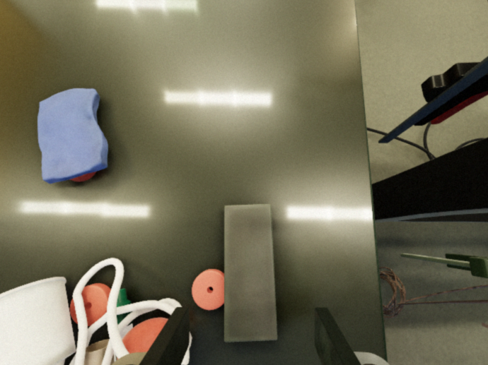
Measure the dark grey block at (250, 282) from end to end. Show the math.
True span ≈ 12.0 cm
Edge pixels: (250, 204), (250, 340)
Span in the image = 340 − 204 = 136 px
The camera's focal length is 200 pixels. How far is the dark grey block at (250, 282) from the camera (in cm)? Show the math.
Depth = focal length × true span ÷ span in the image = 200 × 12.0 ÷ 136 = 17.6 cm
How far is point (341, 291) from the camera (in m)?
0.210
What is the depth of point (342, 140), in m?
0.245
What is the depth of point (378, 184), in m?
0.593
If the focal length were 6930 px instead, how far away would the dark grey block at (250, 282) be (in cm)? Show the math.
Depth = focal length × true span ÷ span in the image = 6930 × 12.0 ÷ 136 = 611.5 cm
